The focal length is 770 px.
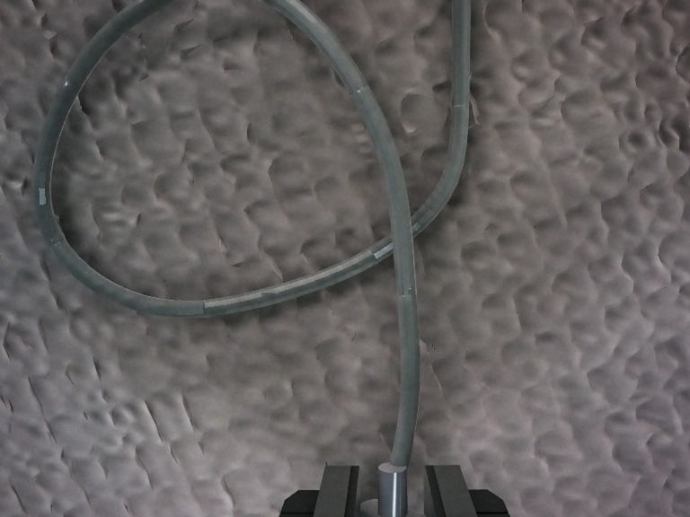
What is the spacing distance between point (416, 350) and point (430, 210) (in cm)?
3.0

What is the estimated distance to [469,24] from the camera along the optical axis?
151 millimetres

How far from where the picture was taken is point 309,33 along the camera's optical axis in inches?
5.29

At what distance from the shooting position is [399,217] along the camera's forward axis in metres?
0.135

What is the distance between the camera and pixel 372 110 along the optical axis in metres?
0.133

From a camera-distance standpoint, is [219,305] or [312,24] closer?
[312,24]

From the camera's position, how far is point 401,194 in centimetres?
13.5

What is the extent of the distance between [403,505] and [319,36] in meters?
0.088

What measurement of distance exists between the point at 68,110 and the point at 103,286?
0.036 metres

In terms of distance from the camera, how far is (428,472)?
5.66 inches

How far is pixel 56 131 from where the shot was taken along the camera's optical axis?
0.156 meters

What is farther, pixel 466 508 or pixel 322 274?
pixel 322 274

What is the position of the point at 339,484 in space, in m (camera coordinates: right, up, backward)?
(-0.001, -0.041, -0.139)

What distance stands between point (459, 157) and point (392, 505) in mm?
69

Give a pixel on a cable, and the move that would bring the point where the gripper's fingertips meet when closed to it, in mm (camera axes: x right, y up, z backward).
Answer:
(372, 256), offset (-4, 52, -11)

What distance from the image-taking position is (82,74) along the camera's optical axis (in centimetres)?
15.1

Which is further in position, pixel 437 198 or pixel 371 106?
pixel 437 198

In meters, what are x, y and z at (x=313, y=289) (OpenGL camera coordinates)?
(-0.007, -0.006, -0.157)
